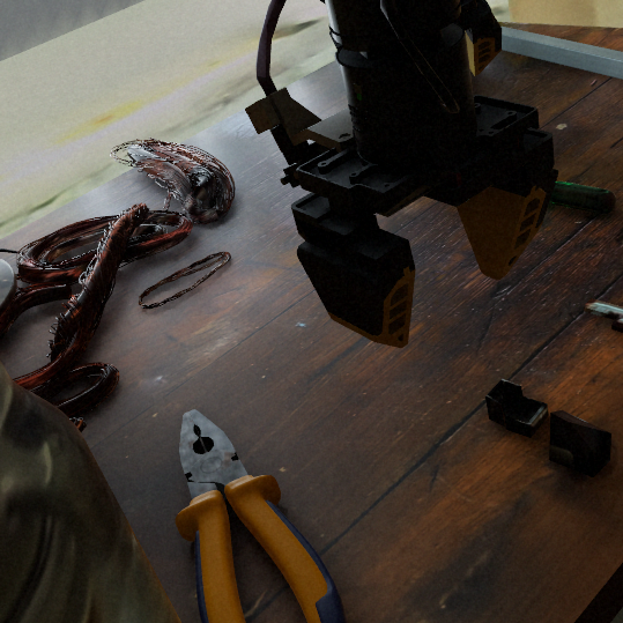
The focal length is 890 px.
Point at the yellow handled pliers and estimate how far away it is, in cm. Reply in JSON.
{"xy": [217, 476], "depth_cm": 48.7}
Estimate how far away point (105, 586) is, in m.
0.300
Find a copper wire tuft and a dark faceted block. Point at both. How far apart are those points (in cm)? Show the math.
Copper wire tuft: at (207, 173), depth ~ 80.2 cm
Dark faceted block: at (568, 446), depth ~ 45.7 cm
Offset across the image ~ 32.8 cm
Depth offset = 80.2 - 45.7 = 34.5 cm
Distance = sqrt(offset across the image**2 + depth offset**2) = sqrt(32.8**2 + 34.5**2) = 47.6 cm
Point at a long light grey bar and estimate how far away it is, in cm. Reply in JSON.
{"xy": [511, 39], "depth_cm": 98.0}
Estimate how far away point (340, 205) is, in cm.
40.6
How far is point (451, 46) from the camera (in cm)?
37.8
